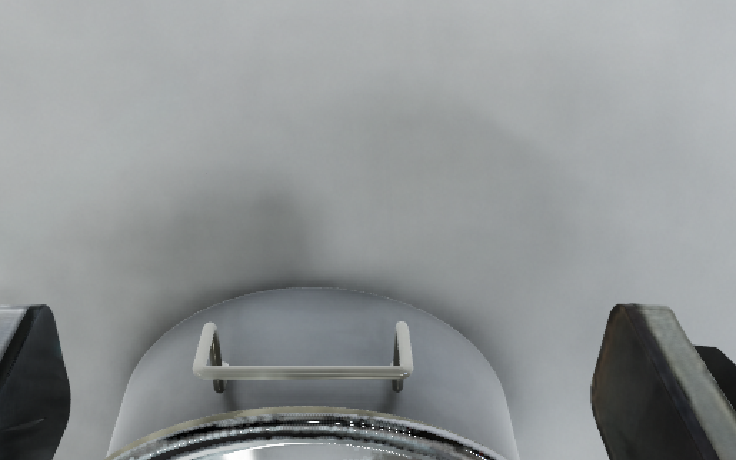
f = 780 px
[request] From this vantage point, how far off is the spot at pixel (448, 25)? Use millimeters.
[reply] 125 millimeters.
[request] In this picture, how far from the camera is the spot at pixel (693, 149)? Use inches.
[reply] 5.5 inches.
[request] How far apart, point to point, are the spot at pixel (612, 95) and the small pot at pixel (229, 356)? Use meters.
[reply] 0.081 meters.
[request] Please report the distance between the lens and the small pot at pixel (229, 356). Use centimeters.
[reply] 14.2 centimeters.
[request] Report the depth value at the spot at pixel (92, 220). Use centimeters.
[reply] 14.5 centimeters.
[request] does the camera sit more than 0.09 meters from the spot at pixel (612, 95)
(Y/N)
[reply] Y.
